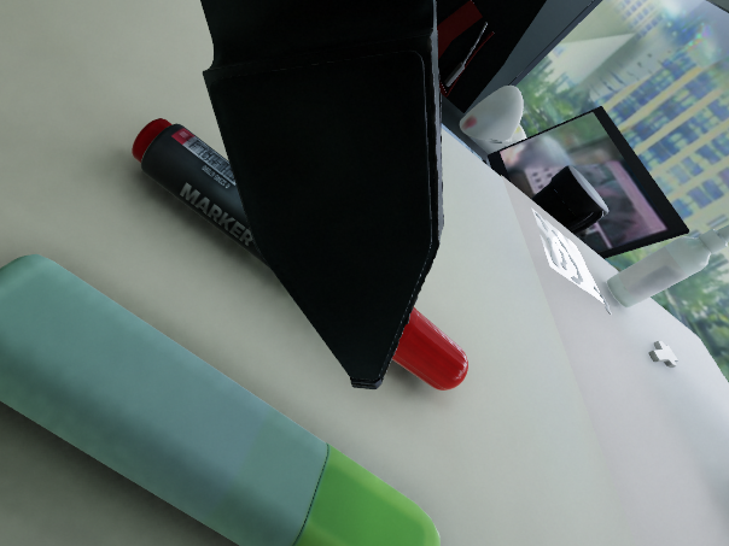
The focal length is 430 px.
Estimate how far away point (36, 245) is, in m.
0.097
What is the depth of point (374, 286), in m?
0.062
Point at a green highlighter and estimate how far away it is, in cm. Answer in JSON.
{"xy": [7, 350], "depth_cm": 7.0}
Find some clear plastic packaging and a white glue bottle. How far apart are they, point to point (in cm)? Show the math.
Clear plastic packaging: pixel (552, 240), depth ≈ 37.4 cm
White glue bottle: pixel (630, 285), depth ≈ 38.7 cm
Difference across the image ≈ 8.7 cm
Depth difference = 38.7 - 37.4 = 1.3 cm
Distance = sqrt(difference across the image^2 + depth difference^2) = sqrt(8.7^2 + 1.3^2) = 8.8 cm
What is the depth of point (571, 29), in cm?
152.0
